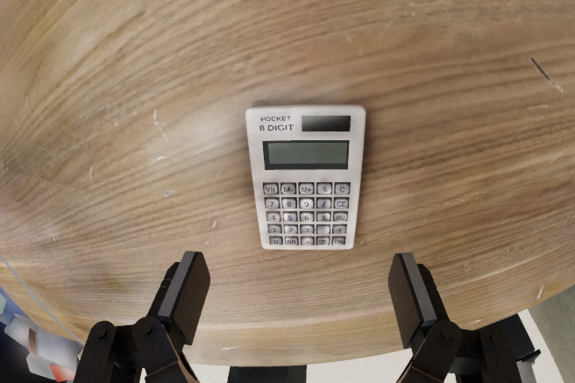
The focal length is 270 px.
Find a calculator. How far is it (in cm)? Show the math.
Pixel: (298, 177)
Opposite edges: (252, 176), (361, 176)
Size in the image = 361 - 252 = 109 px
Actual size ≈ 5.4 cm
Depth = focal length · actual size / size in the image = 270 · 5.4 / 109 = 13.4 cm
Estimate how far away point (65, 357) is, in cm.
85.5
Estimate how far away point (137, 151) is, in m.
0.139
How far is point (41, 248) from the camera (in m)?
0.196
